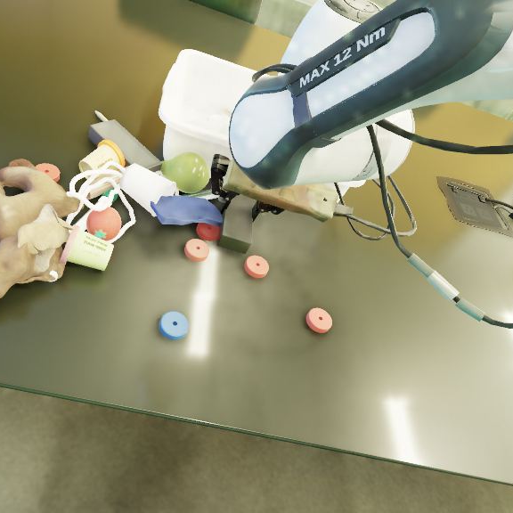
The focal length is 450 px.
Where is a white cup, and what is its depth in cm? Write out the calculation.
Pixel: (134, 175)
Edges: (135, 200), (156, 173)
Apparent size = sqrt((156 - 135)^2 + (200 - 173)^2) = 34 px
Actual size: about 4.9 cm
Depth = focal length * actual size / apparent size = 450 * 4.9 / 34 = 64.9 cm
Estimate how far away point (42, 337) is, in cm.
50.5
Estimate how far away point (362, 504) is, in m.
1.248
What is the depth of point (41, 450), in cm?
109.2
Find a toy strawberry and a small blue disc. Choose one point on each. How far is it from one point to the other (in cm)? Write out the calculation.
Toy strawberry: at (102, 223), depth: about 58.6 cm
Small blue disc: at (177, 321), depth: about 56.0 cm
Offset in the image plane: about 16.1 cm
Depth offset = 58.6 - 56.0 = 2.6 cm
Straight-line distance = sqrt(offset in the image plane^2 + depth offset^2) = sqrt(16.1^2 + 2.6^2) = 16.3 cm
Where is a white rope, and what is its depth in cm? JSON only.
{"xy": [94, 173], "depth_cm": 61.0}
